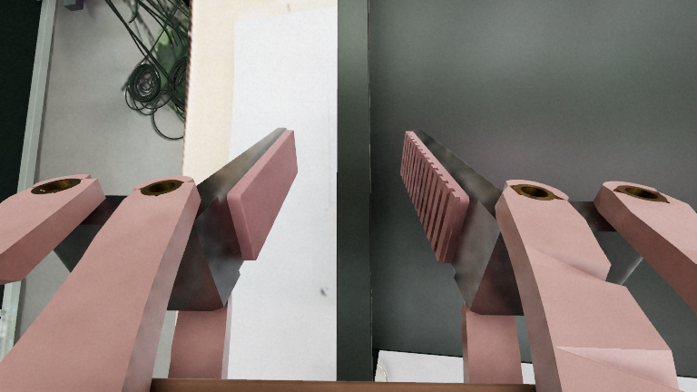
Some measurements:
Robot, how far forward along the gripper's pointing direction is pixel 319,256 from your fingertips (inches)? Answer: 4
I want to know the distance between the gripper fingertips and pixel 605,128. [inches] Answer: 5
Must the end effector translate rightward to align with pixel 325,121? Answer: no
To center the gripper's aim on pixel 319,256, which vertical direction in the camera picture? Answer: down
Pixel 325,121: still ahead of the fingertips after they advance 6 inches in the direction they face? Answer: yes
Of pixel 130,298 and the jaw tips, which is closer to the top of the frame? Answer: the jaw tips
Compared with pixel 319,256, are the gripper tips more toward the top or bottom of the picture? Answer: top
